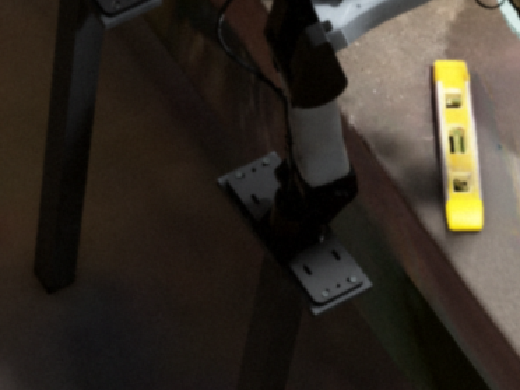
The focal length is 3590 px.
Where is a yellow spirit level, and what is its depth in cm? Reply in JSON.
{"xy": [463, 171], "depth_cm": 422.5}
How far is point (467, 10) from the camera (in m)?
4.376
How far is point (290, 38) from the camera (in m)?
3.827
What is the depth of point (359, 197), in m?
4.323
